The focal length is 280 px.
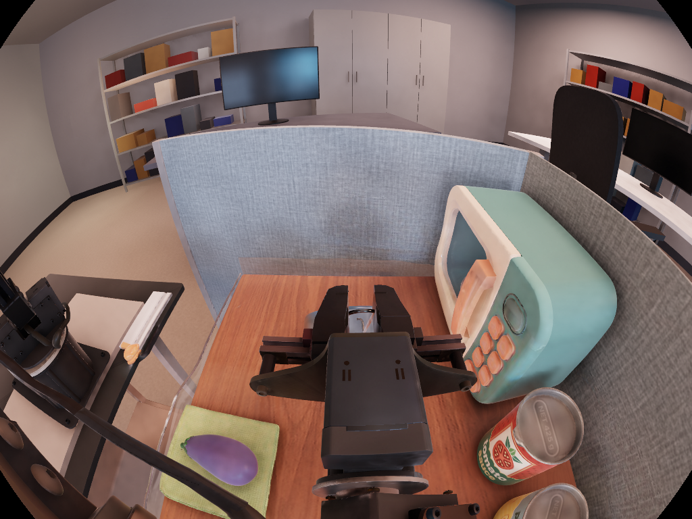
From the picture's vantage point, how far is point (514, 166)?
32.7 centimetres

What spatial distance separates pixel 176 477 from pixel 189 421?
0.23 meters

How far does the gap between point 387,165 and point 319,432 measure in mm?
344

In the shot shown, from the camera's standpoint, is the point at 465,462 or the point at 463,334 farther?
the point at 463,334

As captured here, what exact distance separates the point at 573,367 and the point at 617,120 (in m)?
0.92

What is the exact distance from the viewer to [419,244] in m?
0.45

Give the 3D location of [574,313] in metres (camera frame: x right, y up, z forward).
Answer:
(0.165, -0.039, 0.151)

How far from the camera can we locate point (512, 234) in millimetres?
214

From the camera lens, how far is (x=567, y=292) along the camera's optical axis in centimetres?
15.6

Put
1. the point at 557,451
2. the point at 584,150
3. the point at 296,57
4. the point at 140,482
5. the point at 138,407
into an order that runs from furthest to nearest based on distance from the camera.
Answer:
the point at 296,57 → the point at 584,150 → the point at 138,407 → the point at 140,482 → the point at 557,451

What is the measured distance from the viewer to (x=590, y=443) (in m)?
0.15

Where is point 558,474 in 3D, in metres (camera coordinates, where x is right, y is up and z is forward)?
(0.208, -0.211, 0.157)

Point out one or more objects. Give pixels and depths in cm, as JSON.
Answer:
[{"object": "purple toy eggplant", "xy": [224, 455], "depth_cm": 16.3}, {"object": "tomato sauce can", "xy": [505, 465], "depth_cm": 15.0}, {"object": "teal toy microwave", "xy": [498, 288], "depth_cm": 20.9}]

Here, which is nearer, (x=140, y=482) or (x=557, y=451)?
(x=557, y=451)

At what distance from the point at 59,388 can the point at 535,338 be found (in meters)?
0.46

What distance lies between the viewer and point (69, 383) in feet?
0.59

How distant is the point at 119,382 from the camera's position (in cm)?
24.7

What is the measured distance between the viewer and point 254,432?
21.4 cm
